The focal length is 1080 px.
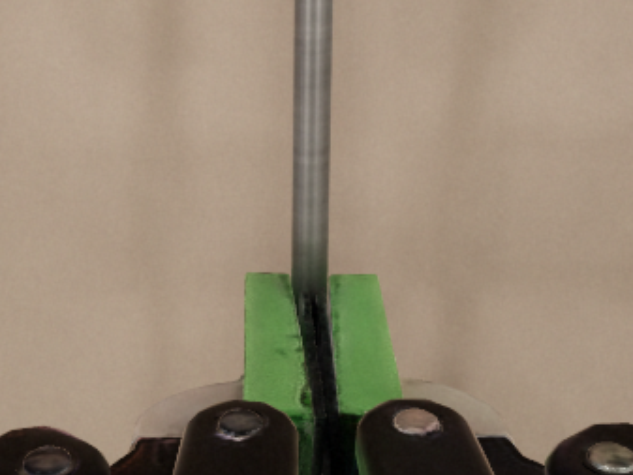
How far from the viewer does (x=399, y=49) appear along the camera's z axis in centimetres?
18.3

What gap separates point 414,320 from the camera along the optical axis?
20.2 centimetres

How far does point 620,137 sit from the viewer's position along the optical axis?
191mm

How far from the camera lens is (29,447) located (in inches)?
4.16

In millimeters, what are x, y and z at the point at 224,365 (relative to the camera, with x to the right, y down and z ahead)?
(-17, 24, 203)

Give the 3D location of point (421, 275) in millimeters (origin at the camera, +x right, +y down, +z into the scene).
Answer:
(19, 7, 199)

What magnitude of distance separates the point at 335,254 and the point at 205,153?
0.098 ft

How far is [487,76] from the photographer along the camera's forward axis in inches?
7.32

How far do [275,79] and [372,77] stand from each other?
17 millimetres

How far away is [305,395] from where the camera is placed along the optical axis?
0.400ft

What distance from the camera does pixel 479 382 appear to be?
20.7 cm

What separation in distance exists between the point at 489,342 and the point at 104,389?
72 mm

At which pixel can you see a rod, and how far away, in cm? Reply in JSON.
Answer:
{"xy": [308, 181], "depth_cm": 14.2}

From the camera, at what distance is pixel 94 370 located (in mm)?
202
